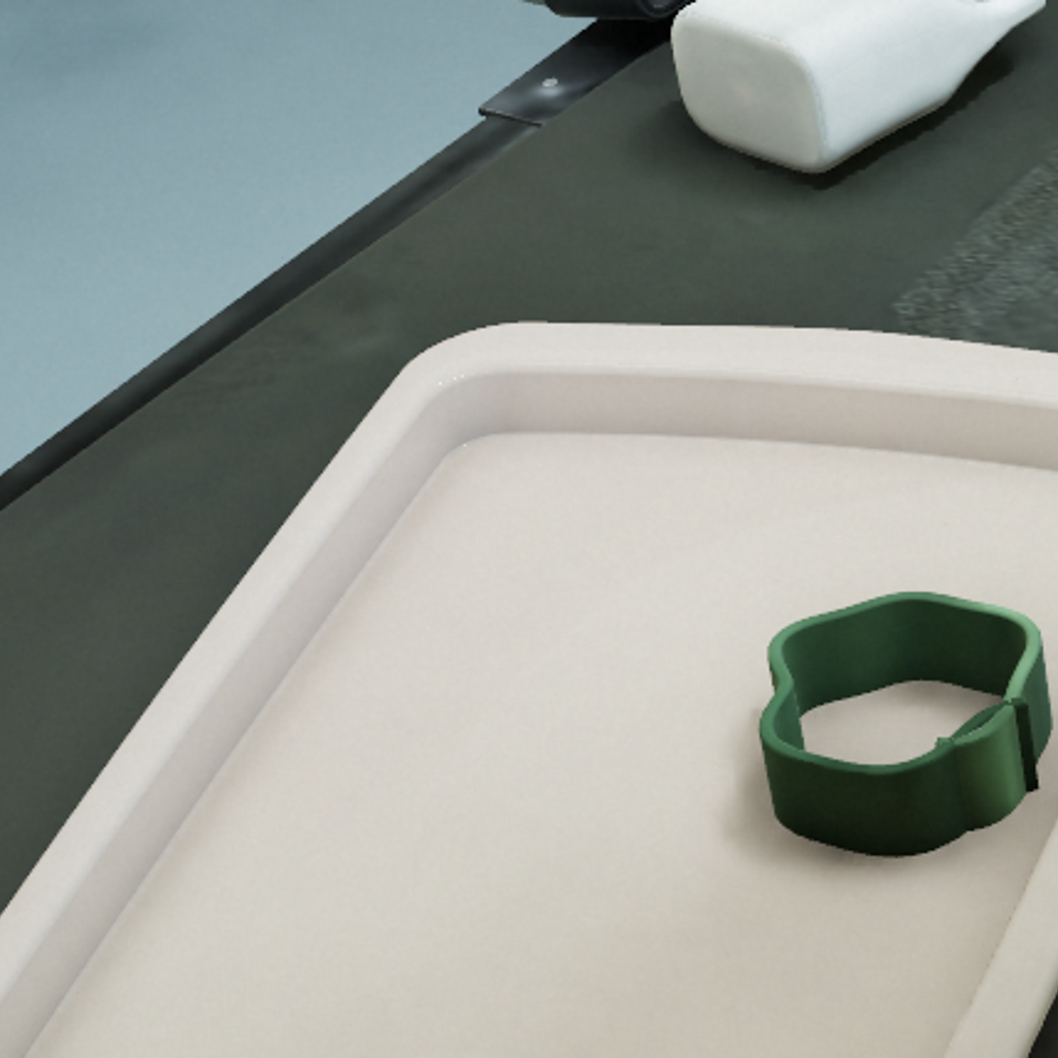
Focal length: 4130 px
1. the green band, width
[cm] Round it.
The physical width of the green band comes out to 4 centimeters.
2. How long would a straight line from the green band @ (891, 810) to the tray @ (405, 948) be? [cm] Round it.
The distance separating the green band @ (891, 810) and the tray @ (405, 948) is roughly 7 centimeters.
